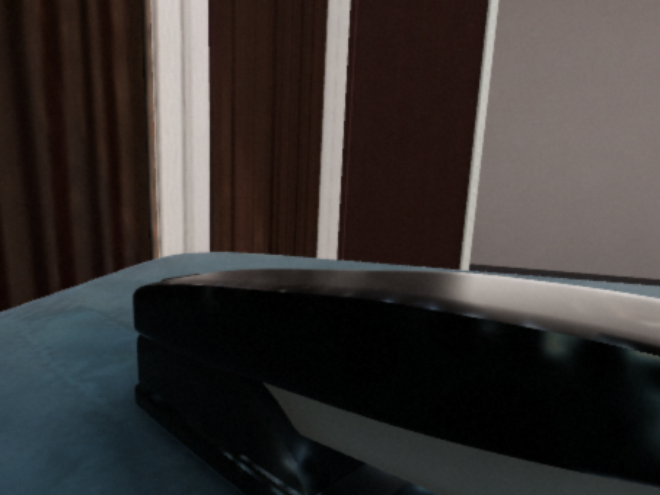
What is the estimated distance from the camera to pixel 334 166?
913mm

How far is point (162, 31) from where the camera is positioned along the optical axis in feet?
1.298

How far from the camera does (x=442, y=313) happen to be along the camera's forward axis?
2.50 inches

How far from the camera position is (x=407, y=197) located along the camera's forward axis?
1.098 m

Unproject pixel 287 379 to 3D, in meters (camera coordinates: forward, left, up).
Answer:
(0.084, 0.007, -0.022)

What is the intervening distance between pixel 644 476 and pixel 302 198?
2.483ft

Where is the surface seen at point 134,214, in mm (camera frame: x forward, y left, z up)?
(415, 164, 27)

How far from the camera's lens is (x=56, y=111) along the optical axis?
334 mm

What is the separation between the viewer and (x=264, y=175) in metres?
0.606

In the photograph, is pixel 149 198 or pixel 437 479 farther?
pixel 149 198

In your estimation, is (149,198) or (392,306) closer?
(392,306)

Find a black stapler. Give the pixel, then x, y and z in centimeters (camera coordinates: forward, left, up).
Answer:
(548, 441), at (5.6, -2.3, -2.1)

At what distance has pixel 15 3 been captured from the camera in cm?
30.1

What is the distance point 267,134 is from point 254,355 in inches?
21.47

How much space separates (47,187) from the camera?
33.2 centimetres

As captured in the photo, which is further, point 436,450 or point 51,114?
point 51,114

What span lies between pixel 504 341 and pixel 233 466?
0.064m

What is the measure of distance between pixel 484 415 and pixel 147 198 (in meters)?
0.405
